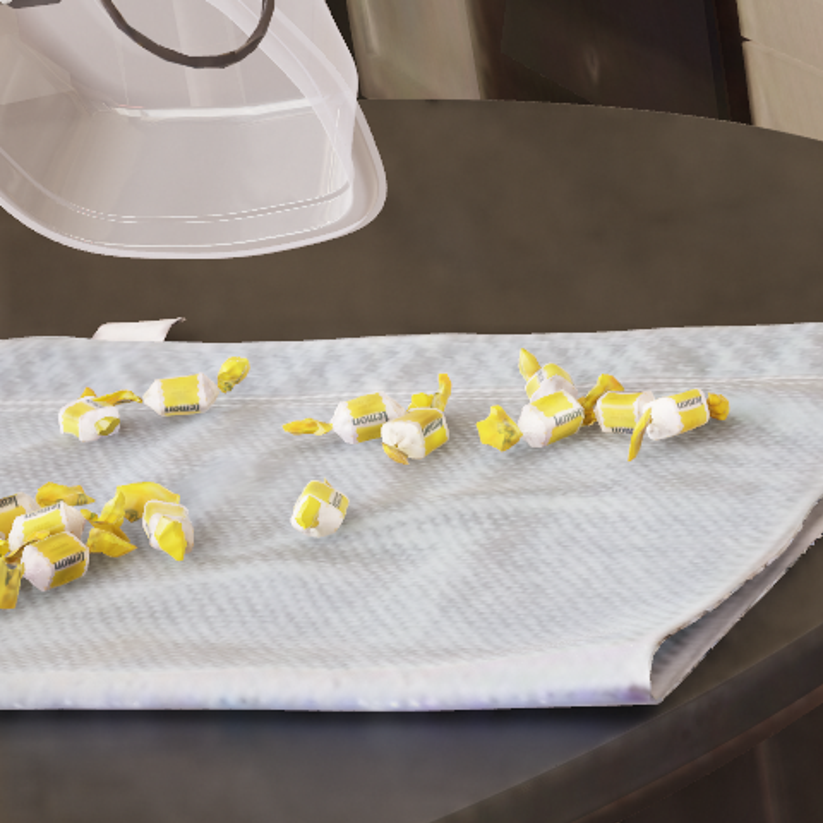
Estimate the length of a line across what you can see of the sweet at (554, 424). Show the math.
Real span ≈ 1.6 cm
Opposite edges: (546, 396), (559, 440)
Span in pixels = sqrt((559 - 546)^2 + (440 - 396)^2) = 46 px
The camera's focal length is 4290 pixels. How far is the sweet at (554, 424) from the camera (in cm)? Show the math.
Distance from the camera = focal length * real span / span in pixels = 4290 * 1.6 / 46 = 149.2 cm
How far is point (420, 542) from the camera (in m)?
1.371
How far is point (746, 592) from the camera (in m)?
1.299
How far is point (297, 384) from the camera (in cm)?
156.3
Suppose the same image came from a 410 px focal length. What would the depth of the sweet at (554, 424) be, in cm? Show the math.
Distance from the camera = focal length * real span / span in pixels = 410 * 1.6 / 46 = 14.3 cm
